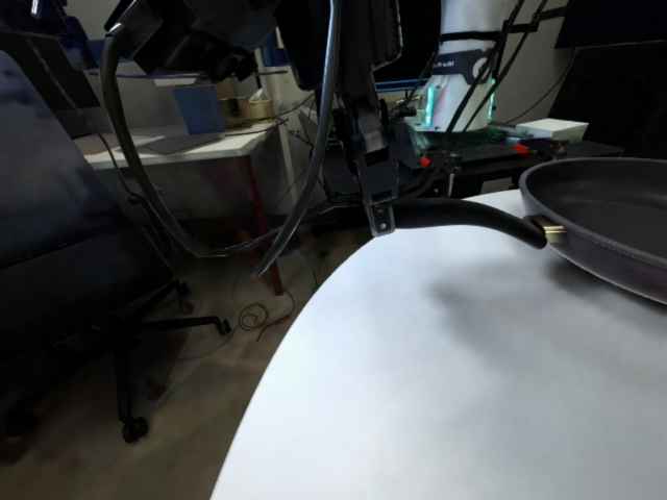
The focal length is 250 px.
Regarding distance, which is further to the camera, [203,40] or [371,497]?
[371,497]

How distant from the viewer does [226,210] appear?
1.81 metres

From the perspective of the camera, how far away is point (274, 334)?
3.688ft

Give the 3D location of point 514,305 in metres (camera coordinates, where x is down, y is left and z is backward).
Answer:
(0.055, -0.179, -0.251)

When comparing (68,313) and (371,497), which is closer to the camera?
(371,497)

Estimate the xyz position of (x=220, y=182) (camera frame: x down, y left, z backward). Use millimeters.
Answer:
(-448, 754, -1694)

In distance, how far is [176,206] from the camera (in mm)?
1774

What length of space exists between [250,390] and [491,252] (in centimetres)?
94.5

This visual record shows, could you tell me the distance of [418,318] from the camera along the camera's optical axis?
24.8 centimetres

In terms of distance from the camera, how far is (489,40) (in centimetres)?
47.4

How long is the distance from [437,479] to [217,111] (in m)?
1.29

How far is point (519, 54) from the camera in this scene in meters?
1.38

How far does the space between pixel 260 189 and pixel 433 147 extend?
1.39 meters

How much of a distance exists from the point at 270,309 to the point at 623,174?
1.21m

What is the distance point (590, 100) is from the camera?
1.19 meters

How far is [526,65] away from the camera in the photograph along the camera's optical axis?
1412 millimetres

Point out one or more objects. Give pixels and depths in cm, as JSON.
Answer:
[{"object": "office chair", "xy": [39, 294], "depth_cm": 68.1}, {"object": "blue box", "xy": [192, 106], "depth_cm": 105.7}, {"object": "pan", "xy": [571, 194], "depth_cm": 39.8}]

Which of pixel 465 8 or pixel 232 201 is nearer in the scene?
pixel 465 8
